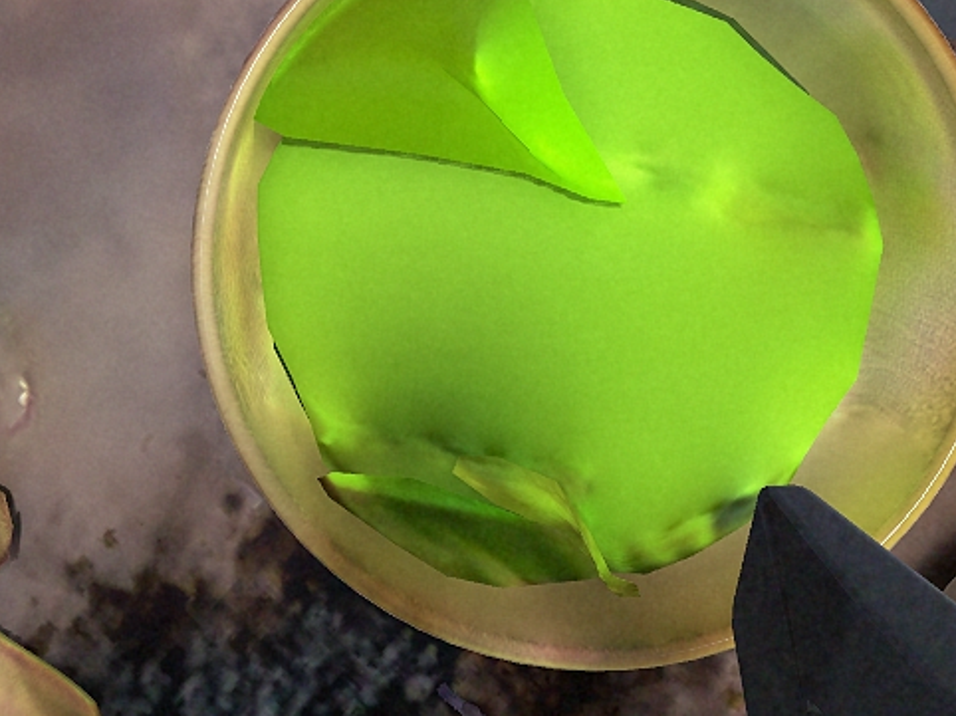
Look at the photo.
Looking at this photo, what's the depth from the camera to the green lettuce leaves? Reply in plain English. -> From the lens, the green lettuce leaves are about 0.204m away.
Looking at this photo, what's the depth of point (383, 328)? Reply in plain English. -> From the lens, point (383, 328) is about 0.205m away.
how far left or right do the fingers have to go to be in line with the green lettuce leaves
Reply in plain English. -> With respect to the gripper tips, the lateral displacement of the green lettuce leaves is 0.023m to the right.
